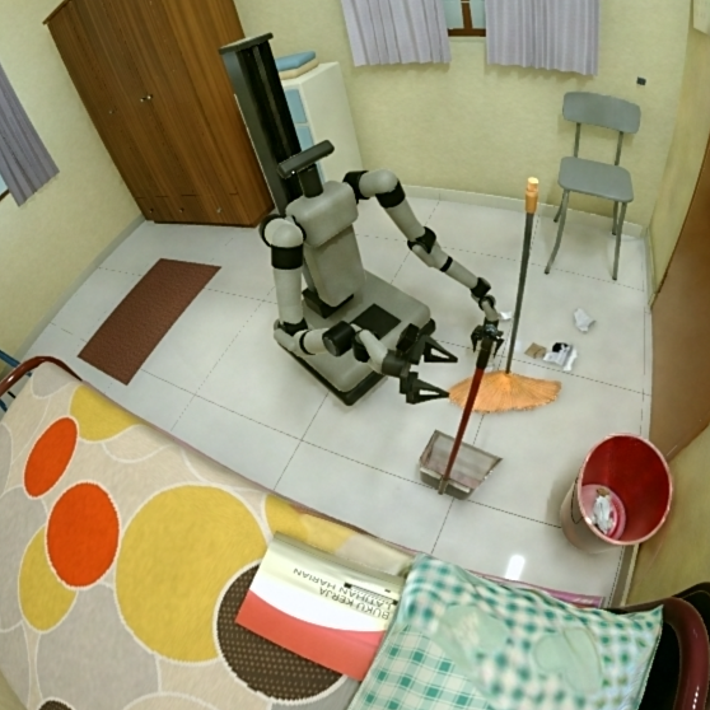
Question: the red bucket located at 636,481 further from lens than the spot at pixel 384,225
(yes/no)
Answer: No

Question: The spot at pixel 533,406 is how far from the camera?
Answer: 1.4m

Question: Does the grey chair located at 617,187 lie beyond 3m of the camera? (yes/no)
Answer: No

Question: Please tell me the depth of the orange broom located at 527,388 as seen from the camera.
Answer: 1.4m

